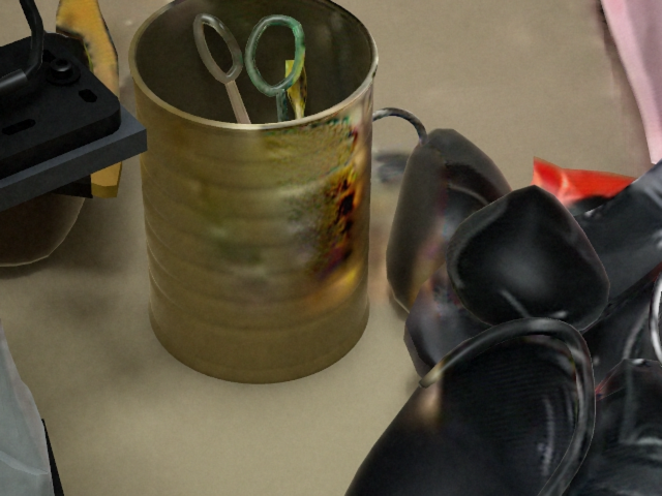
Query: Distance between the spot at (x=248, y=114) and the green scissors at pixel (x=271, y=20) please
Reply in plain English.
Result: Somewhere around 7.1 centimeters.
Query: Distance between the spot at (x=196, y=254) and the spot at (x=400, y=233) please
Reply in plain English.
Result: Somewhere around 11.6 centimeters.
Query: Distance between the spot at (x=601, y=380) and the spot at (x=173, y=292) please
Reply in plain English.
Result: Somewhere around 22.0 centimeters.
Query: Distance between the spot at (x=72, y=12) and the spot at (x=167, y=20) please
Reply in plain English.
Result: Somewhere around 10.2 centimeters.
